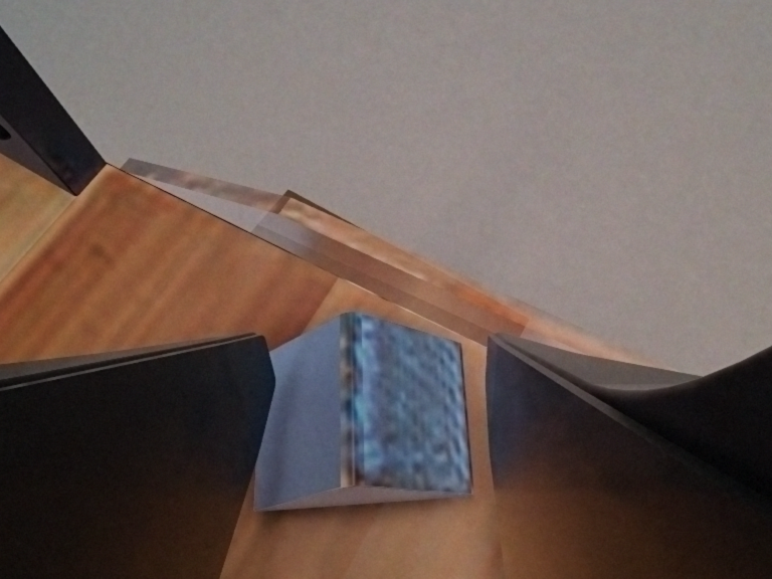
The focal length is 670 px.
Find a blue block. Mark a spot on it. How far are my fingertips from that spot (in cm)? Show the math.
Where the fingertips would meet: at (378, 356), depth ≈ 10.8 cm
Blue block: at (364, 409), depth ≈ 10.9 cm
Ahead = object depth − fingertip depth = 10.9 − 10.8 = 0.1 cm
Right of the fingertips ≈ -0.2 cm
Down from the fingertips ≈ 0.9 cm
Total distance = √(ahead² + right² + down²) = √(0.1² + (-0.2)² + 0.9²) = 0.9 cm
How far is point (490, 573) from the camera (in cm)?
11.6
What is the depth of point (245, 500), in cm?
12.1
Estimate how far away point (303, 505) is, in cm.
11.7
